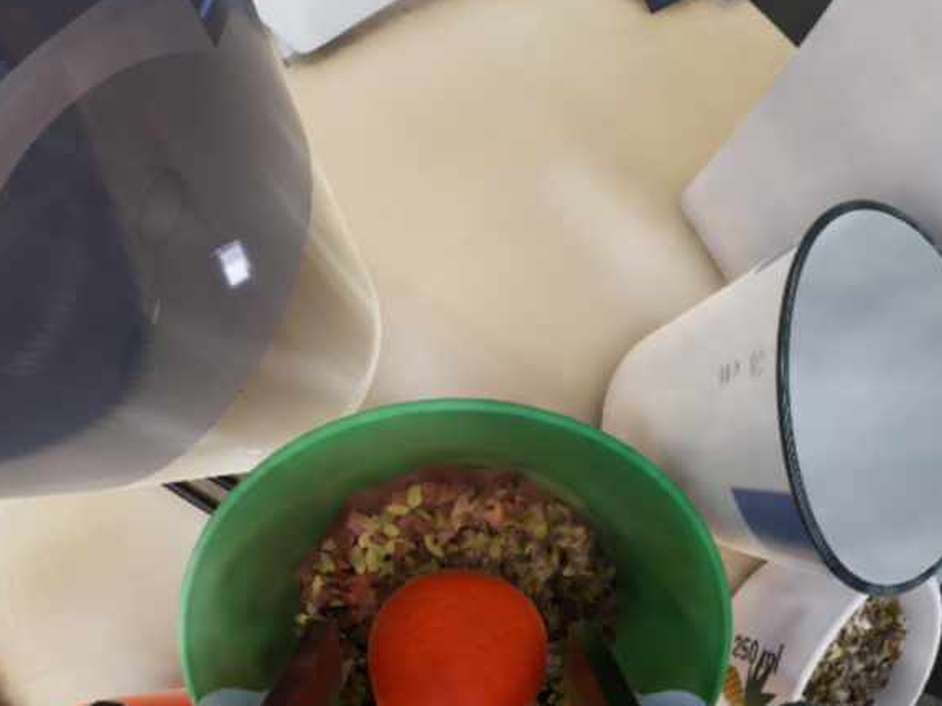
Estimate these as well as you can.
distance gripper fingertips→the surface at [381, 392]? Approximately 8.2 cm.
Are my fingertips within 20 cm of the surface at [628, 422]? Yes
